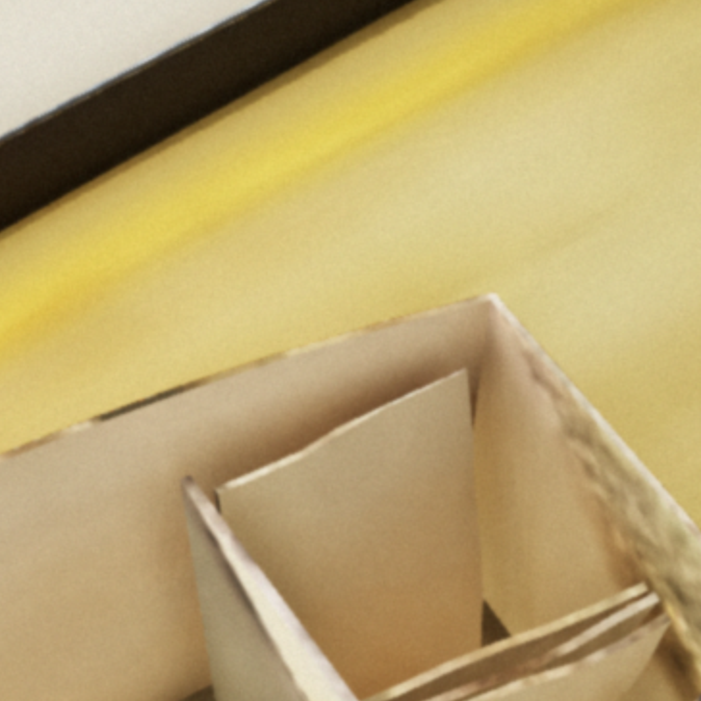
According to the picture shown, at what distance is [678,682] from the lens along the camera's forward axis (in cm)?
20.1

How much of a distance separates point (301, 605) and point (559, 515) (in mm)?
37

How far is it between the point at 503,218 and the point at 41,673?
0.448 feet

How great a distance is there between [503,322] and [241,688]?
64mm

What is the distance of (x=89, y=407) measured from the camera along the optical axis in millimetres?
282

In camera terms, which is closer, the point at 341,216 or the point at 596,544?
the point at 596,544

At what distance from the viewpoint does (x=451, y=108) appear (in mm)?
328

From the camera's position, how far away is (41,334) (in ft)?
0.957

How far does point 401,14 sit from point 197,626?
164mm

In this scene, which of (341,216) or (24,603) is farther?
(341,216)

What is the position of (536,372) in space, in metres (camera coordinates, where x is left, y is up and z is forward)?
(-0.023, -0.003, 0.200)

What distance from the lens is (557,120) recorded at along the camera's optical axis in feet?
1.067

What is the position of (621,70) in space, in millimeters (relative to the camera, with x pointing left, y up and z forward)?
(-56, 57, 334)

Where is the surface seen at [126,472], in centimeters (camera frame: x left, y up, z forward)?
(2.9, -1.6, 19.9)

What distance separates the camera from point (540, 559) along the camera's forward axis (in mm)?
225

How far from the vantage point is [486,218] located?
0.309 metres

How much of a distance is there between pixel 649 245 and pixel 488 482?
9.2cm

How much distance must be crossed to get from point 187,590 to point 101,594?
1.5cm

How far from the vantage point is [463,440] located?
0.686 ft

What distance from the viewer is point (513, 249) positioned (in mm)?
304
